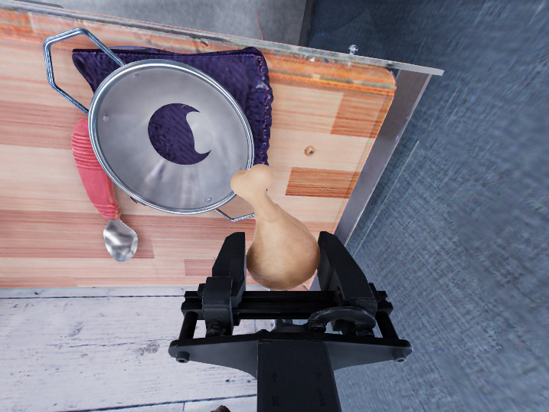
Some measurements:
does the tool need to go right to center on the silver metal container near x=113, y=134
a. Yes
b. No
b
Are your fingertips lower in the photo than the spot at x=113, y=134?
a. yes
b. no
a
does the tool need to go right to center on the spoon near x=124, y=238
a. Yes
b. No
b
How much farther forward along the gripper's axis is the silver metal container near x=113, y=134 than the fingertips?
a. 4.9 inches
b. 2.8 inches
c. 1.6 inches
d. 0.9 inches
c
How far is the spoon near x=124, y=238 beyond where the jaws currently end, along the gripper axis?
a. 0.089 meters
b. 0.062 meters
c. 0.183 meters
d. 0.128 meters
b
